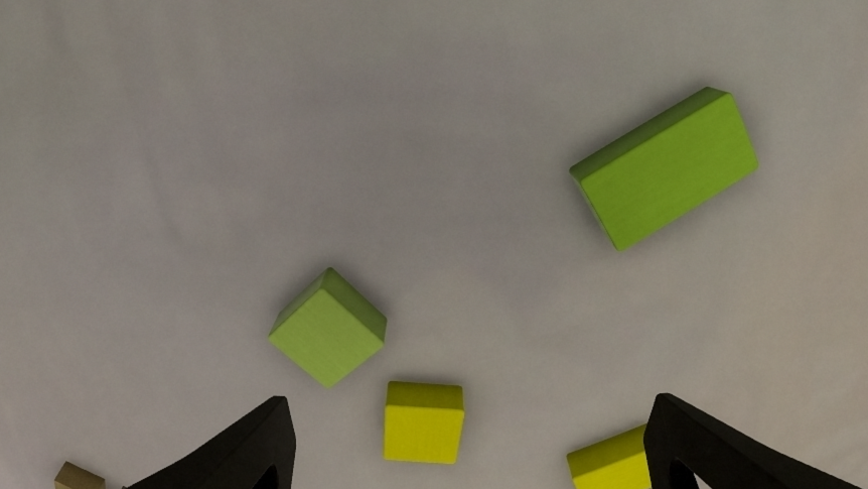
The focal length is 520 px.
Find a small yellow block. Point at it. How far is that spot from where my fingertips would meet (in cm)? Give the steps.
Where the fingertips would meet: pixel (475, 420), depth ≈ 10.9 cm
Small yellow block: pixel (429, 409), depth ≈ 18.1 cm
Ahead = object depth - fingertip depth = 18.1 - 10.9 = 7.2 cm
Right of the fingertips ≈ -1.1 cm
Down from the fingertips ≈ 1.0 cm
Total distance = √(ahead² + right² + down²) = √(7.2² + (-1.1)² + 1.0²) = 7.4 cm
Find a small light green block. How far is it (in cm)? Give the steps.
Pixel: (332, 340)
Opposite edges: (294, 298), (363, 362)
Size in the image = √((363 - 294)² + (362 - 298)²) = 94 px
Actual size ≈ 3.1 cm
Distance = focal length · actual size / size in the image = 520 · 3.1 / 94 = 17.1 cm
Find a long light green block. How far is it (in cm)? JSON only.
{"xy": [630, 188], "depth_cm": 13.9}
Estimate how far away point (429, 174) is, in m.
0.153
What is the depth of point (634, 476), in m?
0.203
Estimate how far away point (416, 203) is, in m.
0.157
